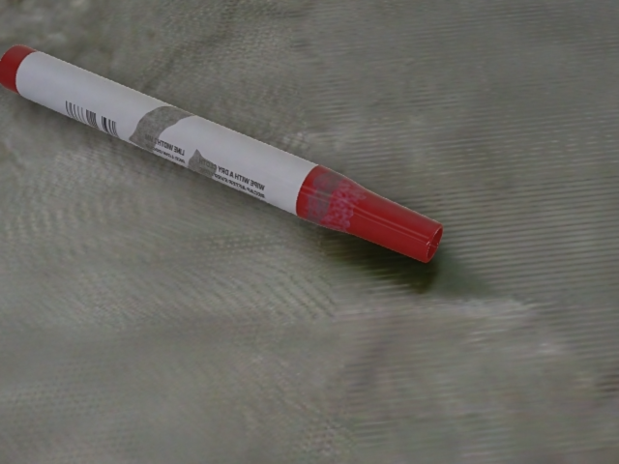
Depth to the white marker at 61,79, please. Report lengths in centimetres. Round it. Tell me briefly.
The white marker at 61,79 is at a depth of 25 centimetres.
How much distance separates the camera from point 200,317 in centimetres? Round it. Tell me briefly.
The range from the camera to point 200,317 is 21 centimetres.
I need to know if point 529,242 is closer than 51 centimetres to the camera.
yes
